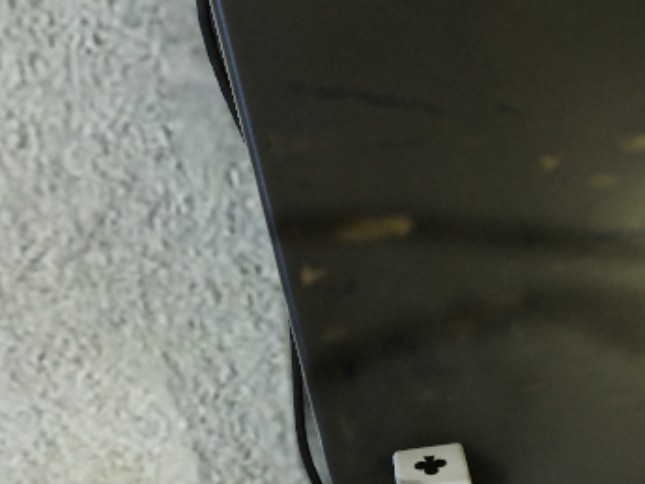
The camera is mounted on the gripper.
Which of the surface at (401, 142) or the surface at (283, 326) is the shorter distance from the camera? the surface at (401, 142)
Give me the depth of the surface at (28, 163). about 58.3 centimeters
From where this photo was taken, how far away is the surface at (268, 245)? about 59.9 centimeters
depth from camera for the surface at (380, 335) about 17.6 centimeters
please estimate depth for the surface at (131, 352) about 62.8 centimeters
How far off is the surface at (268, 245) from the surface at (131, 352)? about 13.8 centimeters
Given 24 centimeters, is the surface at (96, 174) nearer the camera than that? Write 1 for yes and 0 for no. 0
